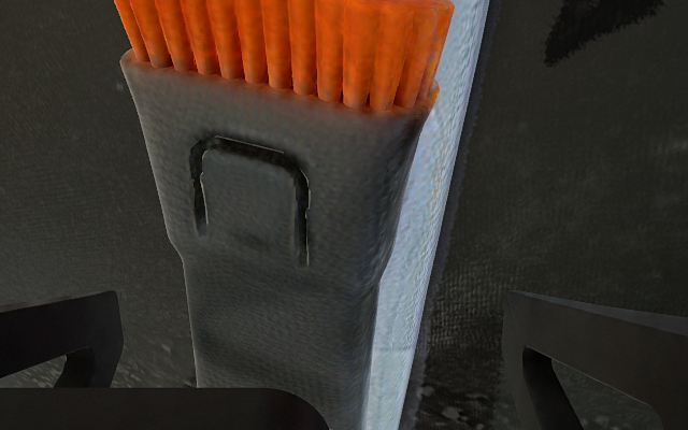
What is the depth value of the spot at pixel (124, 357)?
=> 354mm
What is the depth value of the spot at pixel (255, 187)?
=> 95mm
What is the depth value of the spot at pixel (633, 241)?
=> 189mm
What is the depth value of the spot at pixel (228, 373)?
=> 133mm
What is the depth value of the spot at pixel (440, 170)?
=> 140mm
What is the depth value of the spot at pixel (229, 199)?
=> 98mm
